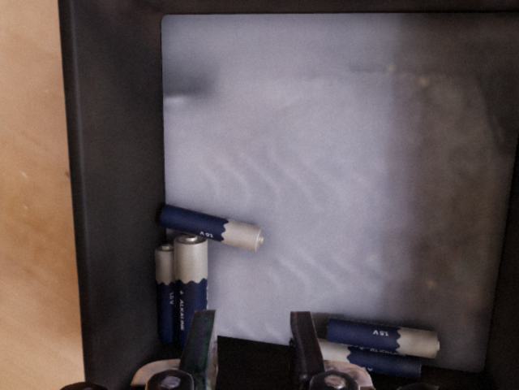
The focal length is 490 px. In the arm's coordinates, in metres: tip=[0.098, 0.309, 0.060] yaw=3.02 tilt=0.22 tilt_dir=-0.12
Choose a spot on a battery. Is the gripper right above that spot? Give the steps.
Battery: pixel (170, 221)
Going straight down, the gripper lands at: (280, 278)
Offset right in the picture: about -0.045 m
Offset up in the picture: about 0.026 m
Picture right, in the arm's axes = (cos(yaw), sin(yaw)) = (cos(3.02), sin(3.02)) = (-0.993, 0.121)
Picture up, in the arm's axes = (-sin(yaw), cos(yaw)) = (-0.121, -0.993)
Move = offset right * picture right + offset up * picture up = -0.045 * (-0.993, 0.121) + 0.026 * (-0.121, -0.993) = (0.042, -0.031) m
Target = tip + move = (0.098, 0.309) + (0.042, -0.031) = (0.140, 0.278) m
Distance to move = sqrt(0.042^2 + (-0.031)^2) = 0.052 m
Lined up (within 0.02 m)? 0.052 >= 0.02, so no
